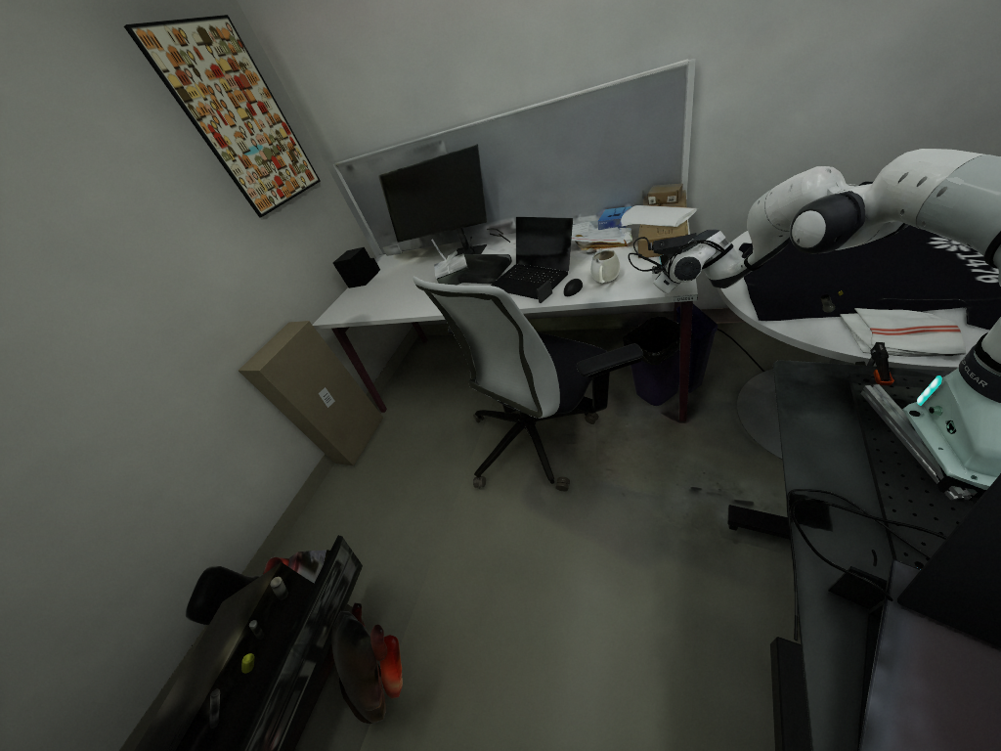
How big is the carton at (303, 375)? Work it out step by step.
Actual span ≈ 80.0 cm
Opposite edges: (268, 340), (368, 440)
Apparent span = √((368 - 268)² + (440 - 340)²) = 141 px
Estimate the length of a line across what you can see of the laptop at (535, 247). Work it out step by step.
Actual span ≈ 36.9 cm
Opposite edges: (525, 297), (542, 217)
Apparent span = √((542 - 525)² + (297 - 217)²) = 82 px
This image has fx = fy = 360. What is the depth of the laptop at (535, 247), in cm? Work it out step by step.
Depth = focal length × actual span / apparent span = 360 × 36.9 / 82 = 162.0 cm
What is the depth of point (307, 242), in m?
2.04
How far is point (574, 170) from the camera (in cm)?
176.1
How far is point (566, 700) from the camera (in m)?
1.17
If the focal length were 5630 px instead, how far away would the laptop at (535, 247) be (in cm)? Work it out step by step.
Depth = focal length × actual span / apparent span = 5630 × 36.9 / 82 = 2533.5 cm
